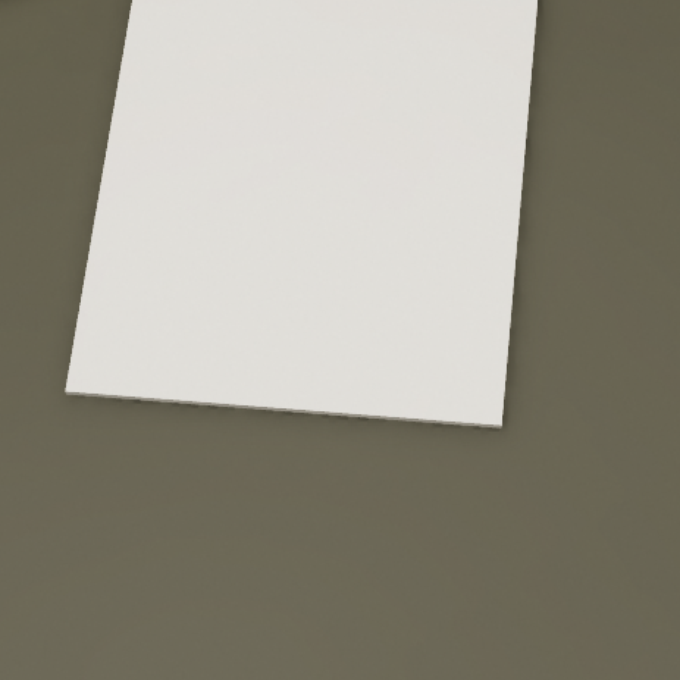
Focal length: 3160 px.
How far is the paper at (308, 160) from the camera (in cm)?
106.3
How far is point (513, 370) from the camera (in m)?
1.02
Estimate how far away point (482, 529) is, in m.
0.99
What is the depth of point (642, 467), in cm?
99.6
